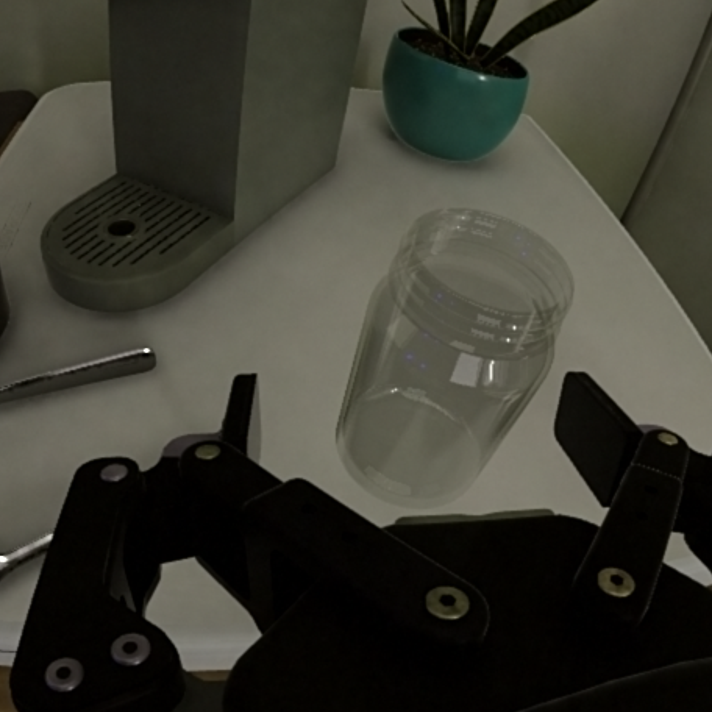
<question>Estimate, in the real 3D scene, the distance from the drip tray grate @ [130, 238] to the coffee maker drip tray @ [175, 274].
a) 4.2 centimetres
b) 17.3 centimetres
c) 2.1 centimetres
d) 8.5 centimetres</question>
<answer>a) 4.2 centimetres</answer>
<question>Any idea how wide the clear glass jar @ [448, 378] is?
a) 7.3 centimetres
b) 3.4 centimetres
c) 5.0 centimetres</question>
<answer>a) 7.3 centimetres</answer>
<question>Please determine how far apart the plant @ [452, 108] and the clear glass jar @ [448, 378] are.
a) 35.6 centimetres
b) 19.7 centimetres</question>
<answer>a) 35.6 centimetres</answer>
